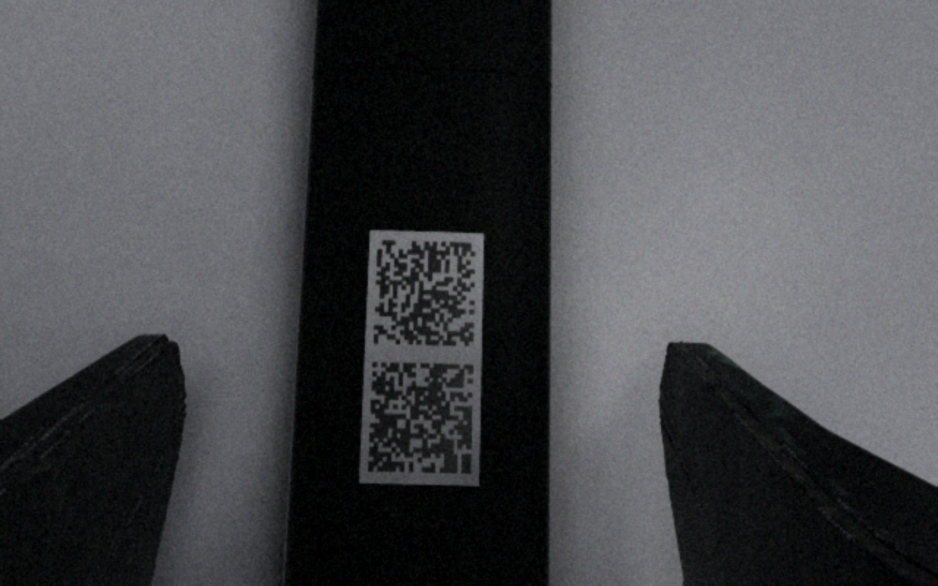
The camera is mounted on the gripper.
What distance along the pointing axis separates the jaws from the surface at (525, 402)?
approx. 0.2in
Tell me whether the surface at (544, 38) is left or right of the end effector.
right
My fingers vs the surface at (525, 402): how far apart, left to right?
right by 0.6in
